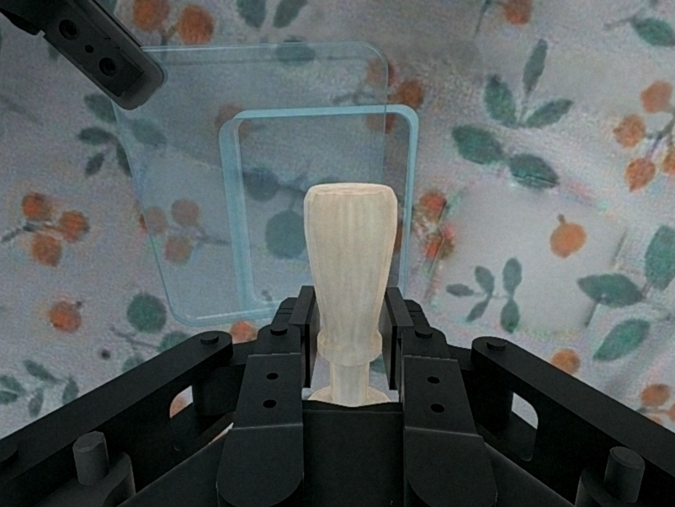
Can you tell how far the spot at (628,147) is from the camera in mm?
~264 millimeters
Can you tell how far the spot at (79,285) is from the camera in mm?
~296 millimeters
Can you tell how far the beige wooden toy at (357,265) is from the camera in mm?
~122 millimeters
